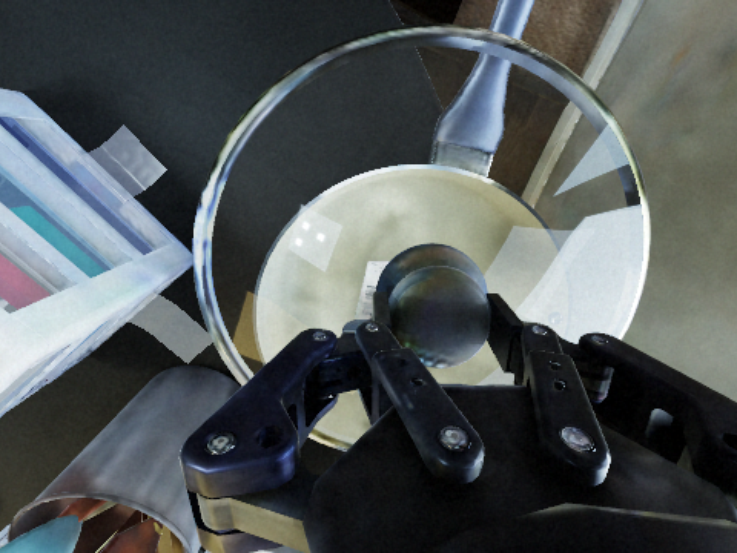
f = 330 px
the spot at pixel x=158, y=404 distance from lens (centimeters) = 32
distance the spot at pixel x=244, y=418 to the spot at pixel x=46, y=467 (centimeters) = 56
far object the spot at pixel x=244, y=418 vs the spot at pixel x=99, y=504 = spot at pixel x=99, y=504
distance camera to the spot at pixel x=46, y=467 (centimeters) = 44
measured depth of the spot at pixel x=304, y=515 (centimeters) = 6
